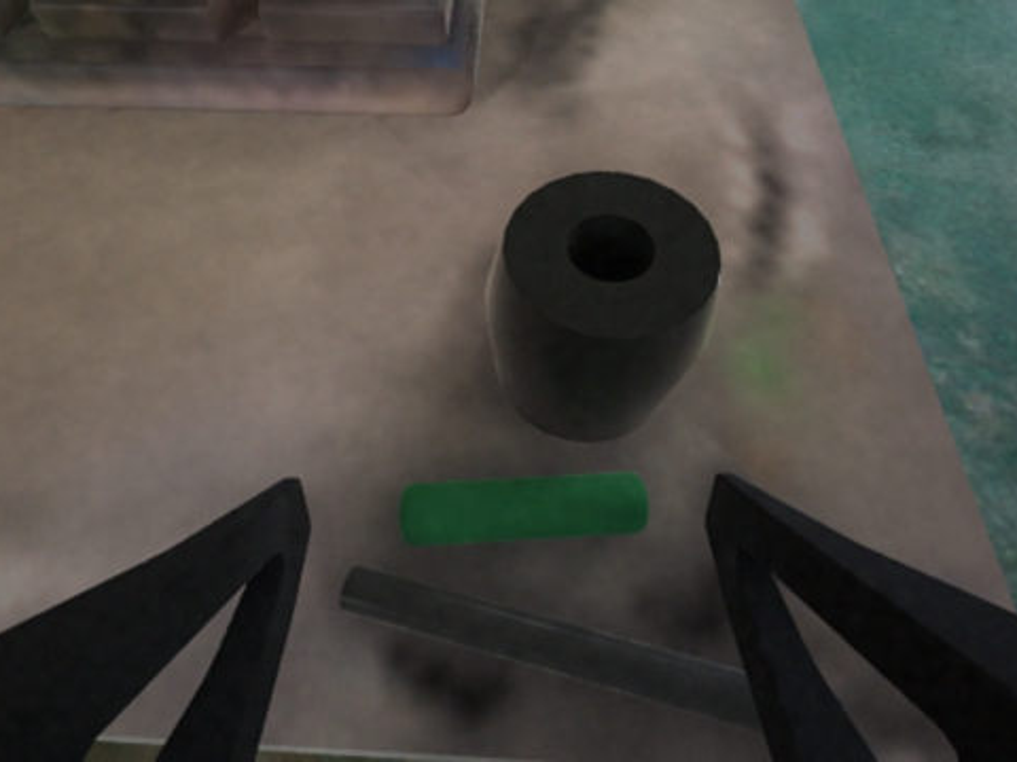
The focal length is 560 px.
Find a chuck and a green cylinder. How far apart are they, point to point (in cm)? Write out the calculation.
Chuck: pixel (636, 271), depth ≈ 12.5 cm
Green cylinder: pixel (571, 511), depth ≈ 12.1 cm
Gap in the image plane ≈ 5.5 cm
Depth gap = 12.5 − 12.1 = 0.4 cm
Total distance = √(gap in the image plane² + depth gap²) = √(5.5² + 0.4²) = 5.5 cm
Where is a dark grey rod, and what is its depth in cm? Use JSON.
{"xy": [696, 688], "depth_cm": 10.9}
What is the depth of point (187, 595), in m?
0.074
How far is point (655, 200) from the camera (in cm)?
12.0
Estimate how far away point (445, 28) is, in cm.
18.7
